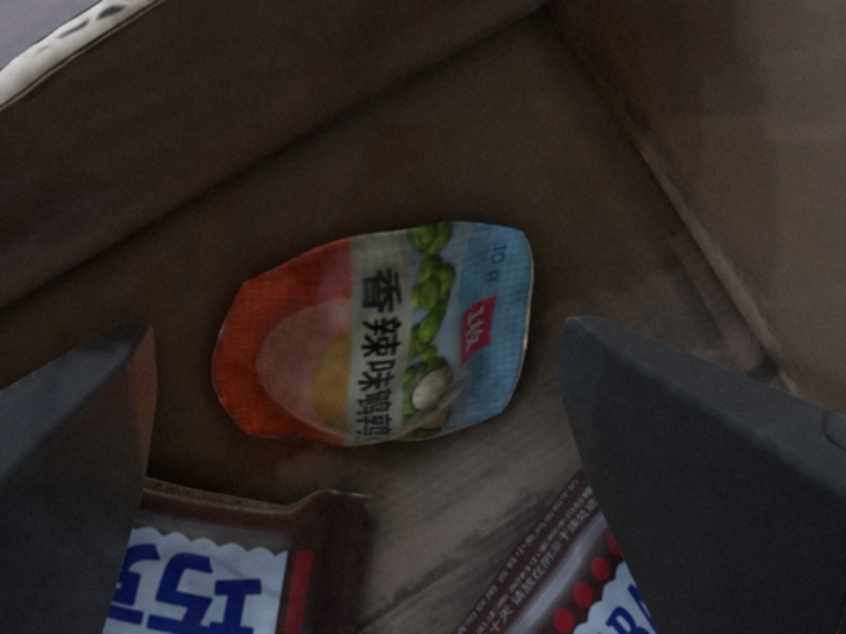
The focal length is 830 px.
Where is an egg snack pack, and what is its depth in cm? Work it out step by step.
Pixel: (343, 322)
Edge pixels: (215, 350), (528, 322)
Size in pixels = √((528 − 215)² + (350 − 322)²) = 314 px
Physical size ≈ 4.9 cm
Distance from the camera = focal length × physical size / size in pixels = 830 × 4.9 / 314 = 13.0 cm
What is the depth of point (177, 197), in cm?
13.0
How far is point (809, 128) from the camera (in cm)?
10.8
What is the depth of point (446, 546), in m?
0.138
